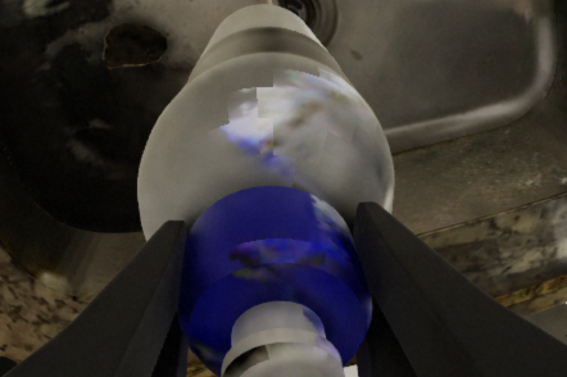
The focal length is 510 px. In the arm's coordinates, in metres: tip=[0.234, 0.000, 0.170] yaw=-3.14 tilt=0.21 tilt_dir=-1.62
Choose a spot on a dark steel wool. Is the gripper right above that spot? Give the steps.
Dark steel wool: at (117, 49)
Where the gripper would land: (255, 41)
Error right in the picture ~ -0.120 m
Error up in the picture ~ -0.034 m
Picture right, in the arm's axes = (cos(yaw), sin(yaw)) = (cos(-3.14), sin(-3.14)) = (-1.000, -0.002)
Picture up, in the arm's axes = (-sin(yaw), cos(yaw)) = (0.002, -1.000)
Move = error right * picture right + error up * picture up = -0.120 * (-1.000, -0.002) + (-0.034) * (0.002, -1.000) = (0.120, 0.034) m
Target = tip + move = (0.234, 0.000) + (0.120, 0.034) = (0.354, 0.034) m
Length of the move = sqrt(0.120**2 + 0.034**2) = 0.125 m
Lined up (within 0.02 m)? 0.125 >= 0.02, so no
